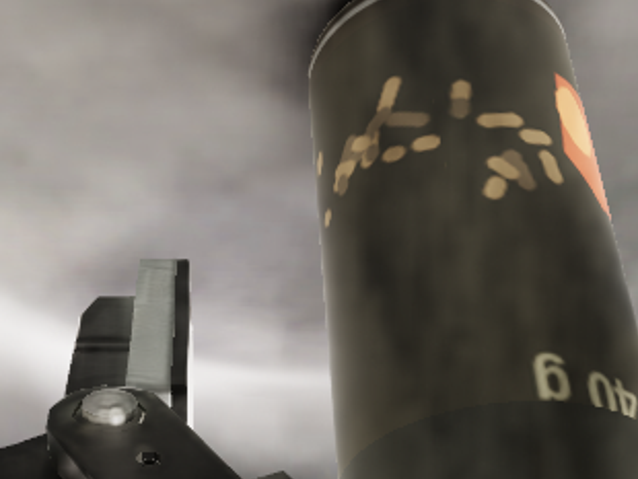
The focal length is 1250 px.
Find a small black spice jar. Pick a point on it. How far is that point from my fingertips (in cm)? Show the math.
Where the fingertips would meet: pixel (420, 301), depth ≈ 17.0 cm
Small black spice jar: pixel (468, 192), depth ≈ 16.0 cm
Forward = object depth - fingertip depth = 16.0 - 17.0 = -1.0 cm
Right of the fingertips ≈ 0.4 cm
Down from the fingertips ≈ -1.4 cm
Total distance = √(forward² + right² + down²) = √((-1.0)² + 0.4² + (-1.4)²) = 1.8 cm
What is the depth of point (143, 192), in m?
0.23
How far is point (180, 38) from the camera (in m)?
0.20
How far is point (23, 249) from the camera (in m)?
0.25
